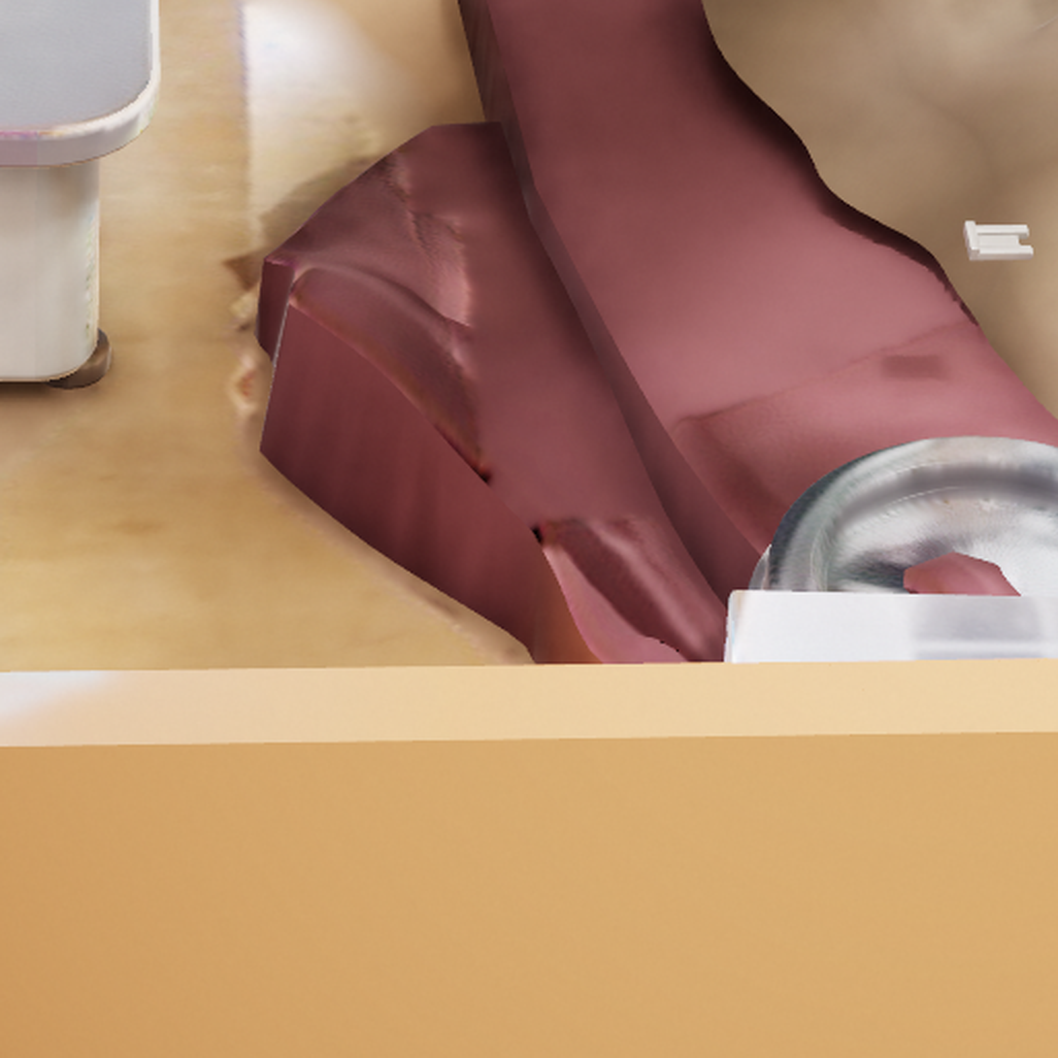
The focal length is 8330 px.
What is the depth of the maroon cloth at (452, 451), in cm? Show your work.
Actual size ≈ 6.0 cm
Opposite edges: (324, 511), (608, 379)
Size in pixels = √((608 - 324)² + (511 - 379)²) = 313 px
Distance from the camera = focal length × actual size / size in pixels = 8330 × 6.0 / 313 = 159.7 cm
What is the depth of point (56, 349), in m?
1.584
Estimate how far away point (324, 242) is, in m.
1.616
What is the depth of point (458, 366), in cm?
157.3
